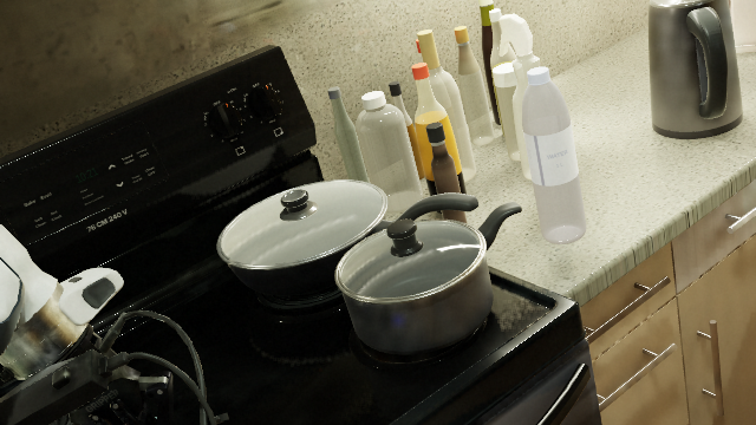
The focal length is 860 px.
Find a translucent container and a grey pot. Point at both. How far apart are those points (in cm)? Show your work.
Translucent container: at (382, 158), depth: about 148.1 cm
Grey pot: at (395, 328), depth: about 101.4 cm
Offset in the image plane: about 23.1 cm
Depth offset = 148.1 - 101.4 = 46.7 cm
Total distance = sqrt(offset in the image plane^2 + depth offset^2) = sqrt(23.1^2 + 46.7^2) = 52.1 cm
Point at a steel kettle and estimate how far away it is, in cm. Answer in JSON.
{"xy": [693, 83], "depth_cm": 146.0}
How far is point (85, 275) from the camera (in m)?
0.839
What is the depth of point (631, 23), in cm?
205.3
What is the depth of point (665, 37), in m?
1.452
